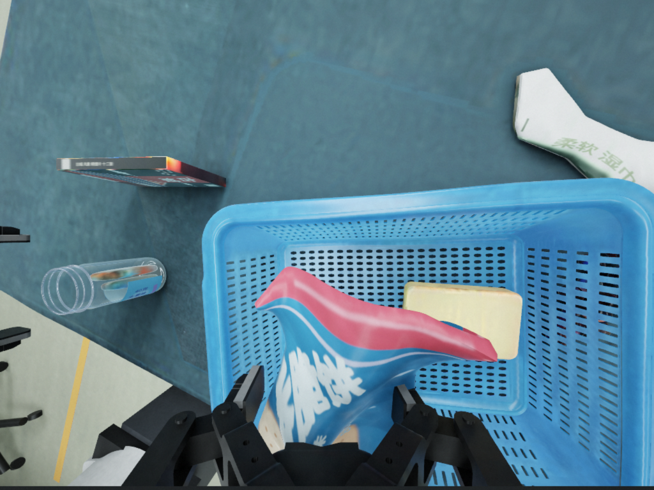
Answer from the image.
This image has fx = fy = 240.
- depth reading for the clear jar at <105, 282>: 27.3 cm
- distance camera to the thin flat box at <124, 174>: 27.3 cm
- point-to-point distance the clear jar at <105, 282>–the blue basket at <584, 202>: 44.2 cm
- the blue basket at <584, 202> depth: 16.7 cm
